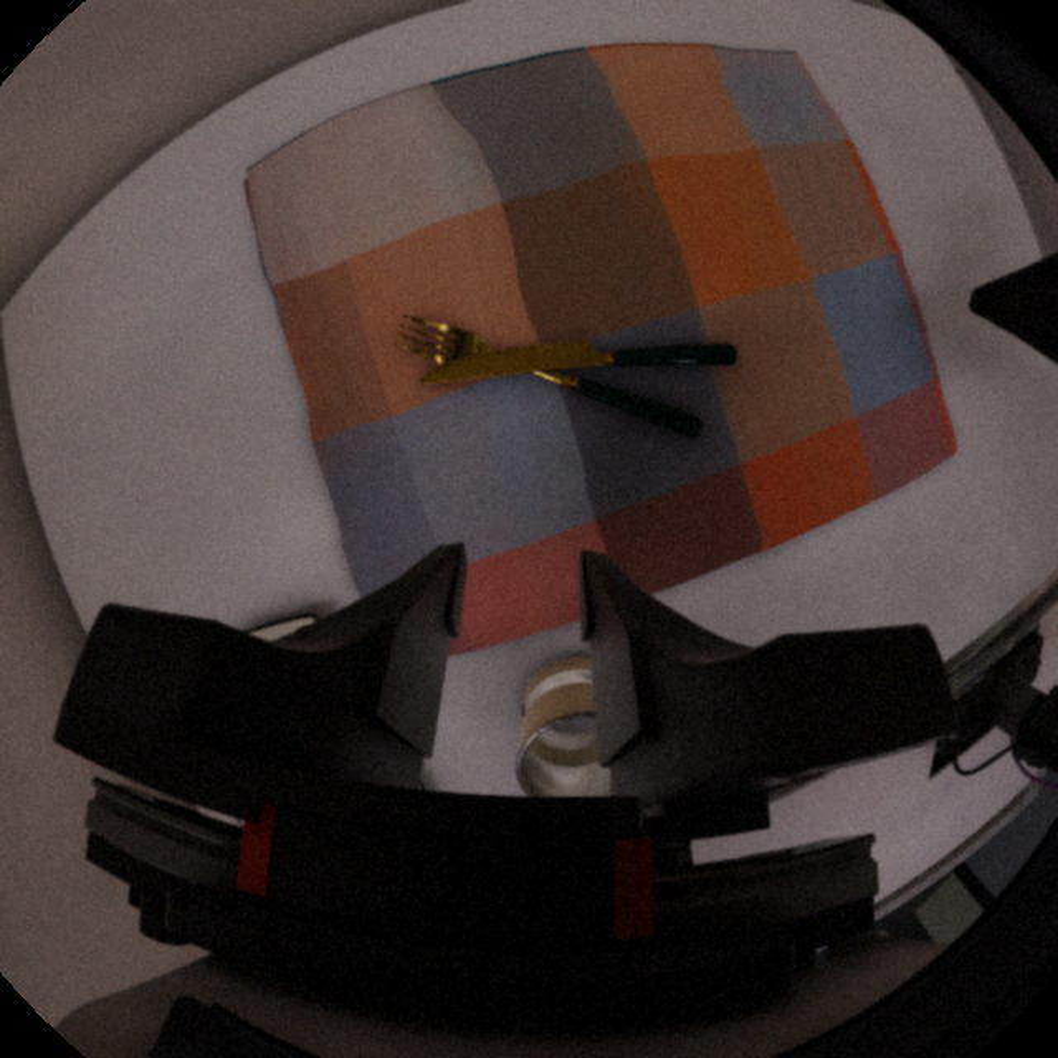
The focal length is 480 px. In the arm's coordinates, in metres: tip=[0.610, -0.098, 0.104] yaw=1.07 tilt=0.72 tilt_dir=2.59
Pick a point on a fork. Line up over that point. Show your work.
Fork: pixel (605, 397)
Spot straight below the gripper: (520, 484)
Error right in the image ≈ 0.050 m
Error up in the image ≈ 0.054 m
Image right, in the arm's axes = (cos(yaw), sin(yaw)) = (cos(1.07), sin(1.07)) = (0.480, 0.877)
Image up, in the arm's axes = (-sin(yaw), cos(yaw)) = (-0.877, 0.480)
Move = error right × image right + error up × image up = 0.050 × (0.480, 0.877) + 0.054 × (-0.877, 0.480) = (-0.023, 0.070) m
Target = tip + move = (0.610, -0.098) + (-0.023, 0.070) = (0.587, -0.028) m
Length of the move = √((-0.023)² + 0.070²) = 0.074 m
Lined up before the move (within 0.02 m)? 0.074 ≥ 0.02, so no
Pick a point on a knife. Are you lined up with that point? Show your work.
Knife: pixel (523, 364)
Spot straight below the gripper: (520, 484)
Error right in the image ≈ 0.001 m
Error up in the image ≈ 0.073 m
Image right, in the arm's axes = (cos(yaw), sin(yaw)) = (cos(1.07), sin(1.07)) = (0.480, 0.877)
Image up, in the arm's axes = (-sin(yaw), cos(yaw)) = (-0.877, 0.480)
Move = error right × image right + error up × image up = 0.001 × (0.480, 0.877) + 0.073 × (-0.877, 0.480) = (-0.064, 0.036) m
Target = tip + move = (0.610, -0.098) + (-0.064, 0.036) = (0.546, -0.062) m
Length of the move = √((-0.064)² + 0.036²) = 0.073 m
Lined up (within 0.02 m)? 0.073 ≥ 0.02, so no
